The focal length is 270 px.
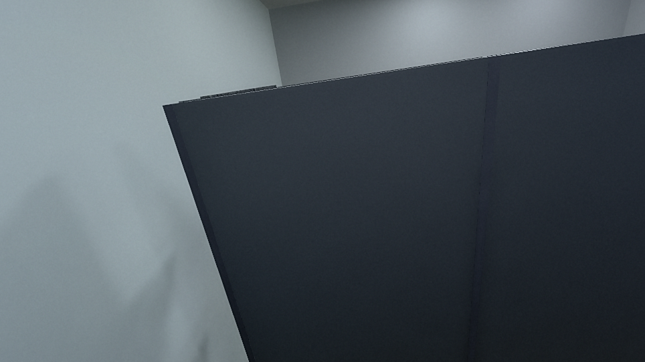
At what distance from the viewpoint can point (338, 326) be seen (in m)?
1.198

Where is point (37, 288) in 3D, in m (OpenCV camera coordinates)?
(-0.753, 0.285, 0.713)

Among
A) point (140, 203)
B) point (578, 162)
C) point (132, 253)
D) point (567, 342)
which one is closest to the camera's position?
point (578, 162)

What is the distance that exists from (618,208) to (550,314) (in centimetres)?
50.3

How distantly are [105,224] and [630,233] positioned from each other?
1857mm

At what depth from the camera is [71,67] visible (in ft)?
2.878

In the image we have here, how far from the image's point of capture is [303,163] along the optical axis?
931mm

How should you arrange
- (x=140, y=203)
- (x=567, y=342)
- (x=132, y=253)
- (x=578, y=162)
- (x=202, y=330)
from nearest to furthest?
(x=578, y=162), (x=132, y=253), (x=140, y=203), (x=567, y=342), (x=202, y=330)

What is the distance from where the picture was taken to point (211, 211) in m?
1.012

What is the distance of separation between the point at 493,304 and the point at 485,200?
48.8cm

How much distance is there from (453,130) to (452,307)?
2.456ft

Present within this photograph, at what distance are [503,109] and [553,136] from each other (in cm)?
19.2

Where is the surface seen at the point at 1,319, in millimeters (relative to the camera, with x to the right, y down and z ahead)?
(-755, 325, 633)

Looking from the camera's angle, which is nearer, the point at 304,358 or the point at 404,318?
the point at 404,318

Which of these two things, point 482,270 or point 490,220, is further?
point 482,270

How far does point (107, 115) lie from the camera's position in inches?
39.11

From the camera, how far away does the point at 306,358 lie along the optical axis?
4.198ft

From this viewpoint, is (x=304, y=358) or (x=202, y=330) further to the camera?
(x=202, y=330)

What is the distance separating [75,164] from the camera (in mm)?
853

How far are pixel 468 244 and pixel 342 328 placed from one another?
0.648 metres

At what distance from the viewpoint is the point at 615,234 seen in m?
0.985

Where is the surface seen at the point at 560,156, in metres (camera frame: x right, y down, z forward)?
(0.776, -0.080, 0.891)

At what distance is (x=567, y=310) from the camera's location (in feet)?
3.671
